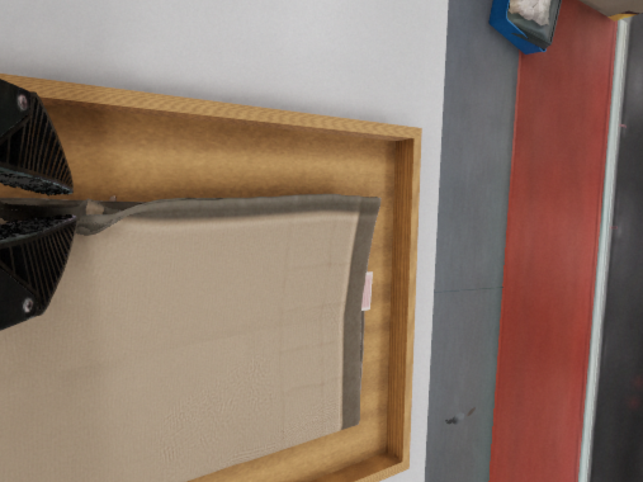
- If we only count the gripper's forward direction, how far is the wooden tray wall at 280,117 from the fingertips (inches)? Just the number.
= 3.6
- left/right distance from the fingertips to the wooden tray wall at 280,117
Use inches.
= right: 3.6
